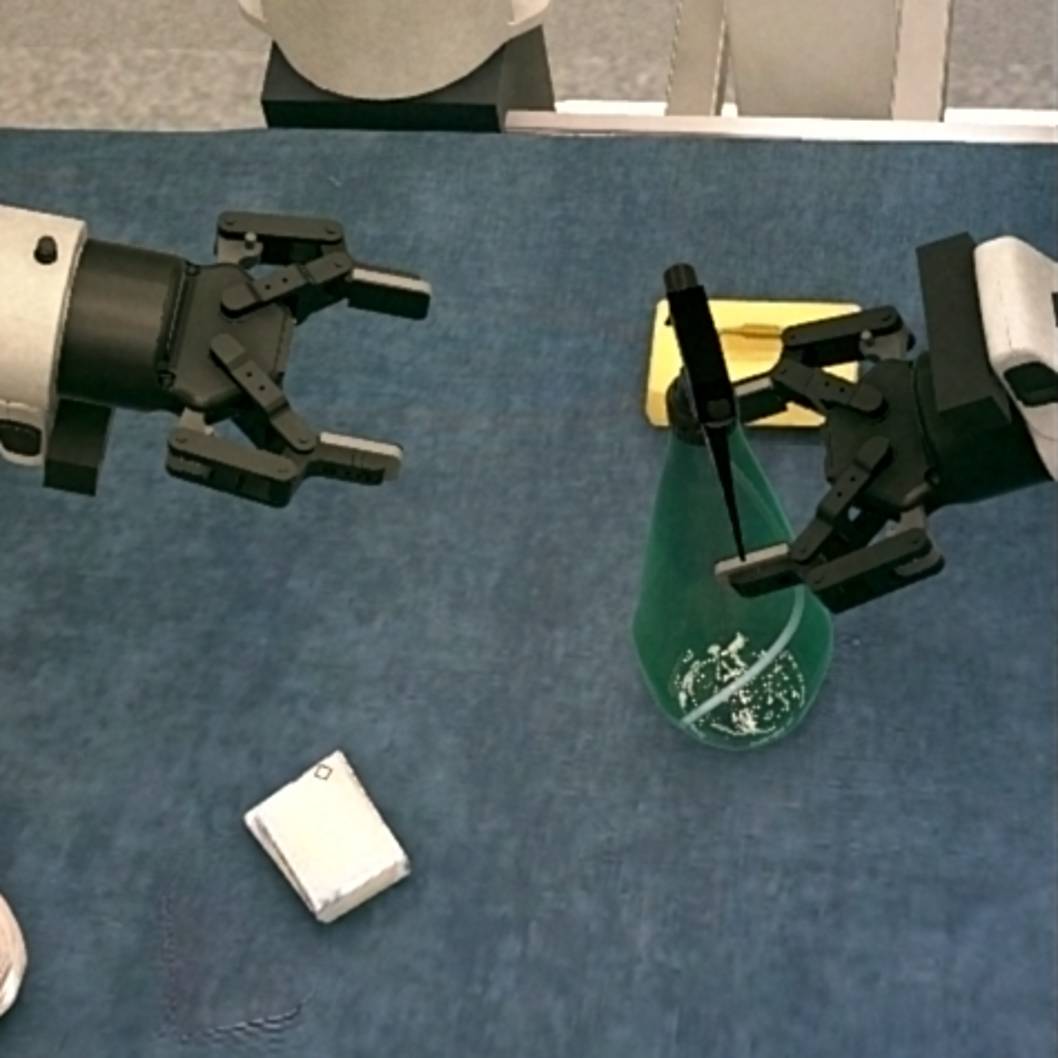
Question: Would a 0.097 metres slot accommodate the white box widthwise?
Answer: Yes.

